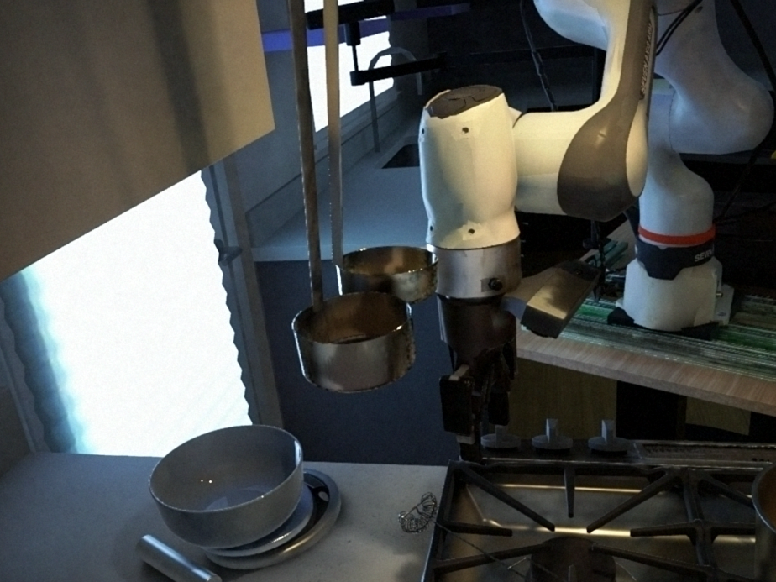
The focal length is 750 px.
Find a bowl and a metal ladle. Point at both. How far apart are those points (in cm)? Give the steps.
Bowl: at (221, 483), depth ≈ 94.5 cm
Metal ladle: at (414, 283), depth ≈ 46.2 cm
Offset across the image ≈ 31.9 cm
Depth offset = 94.5 - 46.2 = 48.3 cm
Distance = √(offset across the image² + depth offset²) = √(31.9² + 48.3²) = 57.9 cm
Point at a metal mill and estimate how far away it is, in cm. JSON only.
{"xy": [175, 568], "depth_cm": 83.7}
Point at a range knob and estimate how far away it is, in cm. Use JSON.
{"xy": [556, 440], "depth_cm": 97.1}
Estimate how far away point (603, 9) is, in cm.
72.9
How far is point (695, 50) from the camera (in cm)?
102.8
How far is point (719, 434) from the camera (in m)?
2.347
